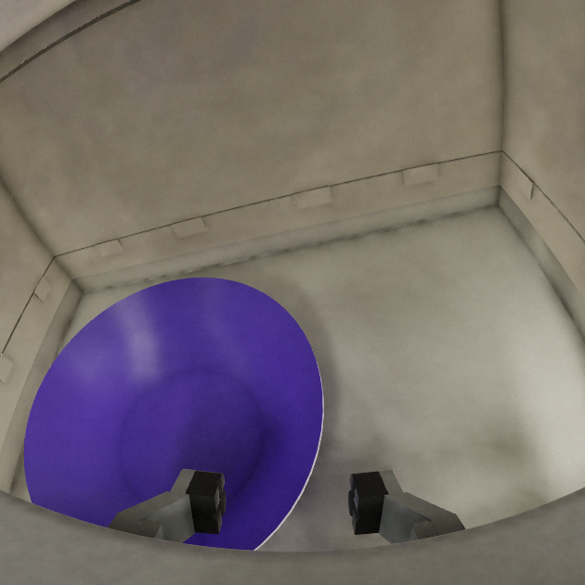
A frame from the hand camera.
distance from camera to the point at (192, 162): 25.5 centimeters.
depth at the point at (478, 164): 26.0 centimeters.
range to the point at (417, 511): 8.9 centimeters.
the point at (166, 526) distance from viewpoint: 9.1 centimeters.
